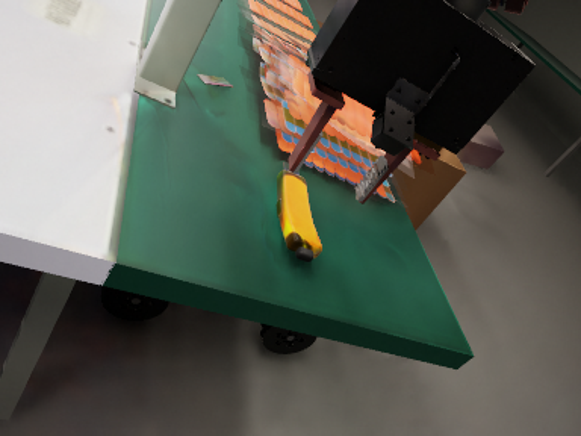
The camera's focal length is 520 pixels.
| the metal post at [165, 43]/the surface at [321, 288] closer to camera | surface at [321, 288] |
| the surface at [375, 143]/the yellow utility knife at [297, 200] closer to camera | surface at [375, 143] |
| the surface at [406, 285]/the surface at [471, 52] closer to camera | surface at [471, 52] |
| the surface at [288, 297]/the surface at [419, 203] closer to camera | surface at [288, 297] |
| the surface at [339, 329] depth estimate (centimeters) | 43.6 |
